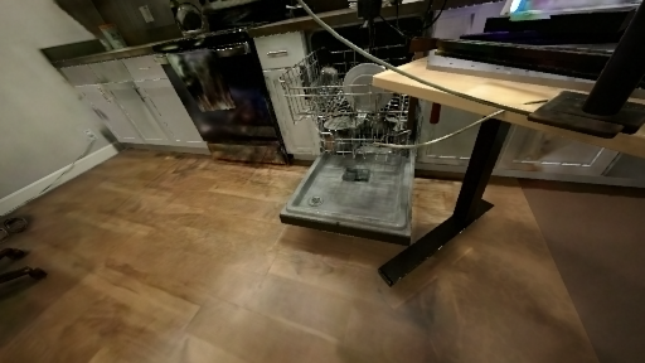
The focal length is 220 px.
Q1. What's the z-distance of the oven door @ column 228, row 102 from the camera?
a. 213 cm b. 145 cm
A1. b

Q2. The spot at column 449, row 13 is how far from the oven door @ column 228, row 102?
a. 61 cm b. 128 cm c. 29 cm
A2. b

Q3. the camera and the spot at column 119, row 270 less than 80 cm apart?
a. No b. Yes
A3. a

